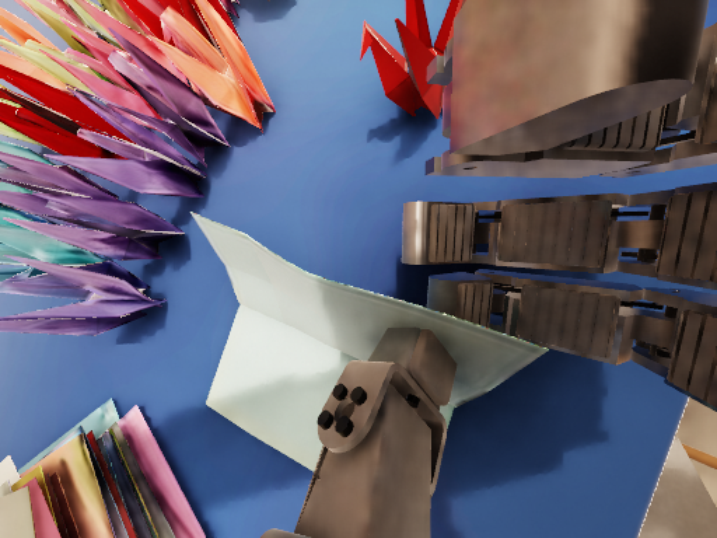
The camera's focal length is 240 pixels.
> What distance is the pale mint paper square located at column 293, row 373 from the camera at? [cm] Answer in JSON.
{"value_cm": 14.1}
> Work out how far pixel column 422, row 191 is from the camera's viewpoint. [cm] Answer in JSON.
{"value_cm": 14.6}
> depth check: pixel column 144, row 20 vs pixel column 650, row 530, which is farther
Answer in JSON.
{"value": "pixel column 650, row 530"}
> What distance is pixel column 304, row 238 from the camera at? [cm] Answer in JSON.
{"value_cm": 15.7}
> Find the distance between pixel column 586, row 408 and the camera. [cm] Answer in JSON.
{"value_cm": 11.6}
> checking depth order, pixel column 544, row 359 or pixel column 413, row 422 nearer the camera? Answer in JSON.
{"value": "pixel column 413, row 422"}
